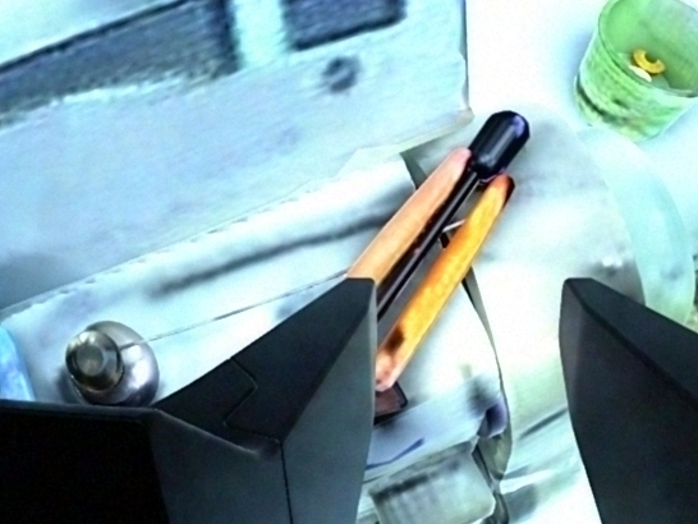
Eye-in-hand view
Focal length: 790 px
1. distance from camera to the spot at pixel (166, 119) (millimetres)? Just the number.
180
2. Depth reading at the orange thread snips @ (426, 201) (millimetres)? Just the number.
201
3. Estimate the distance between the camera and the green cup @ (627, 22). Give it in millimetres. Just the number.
443
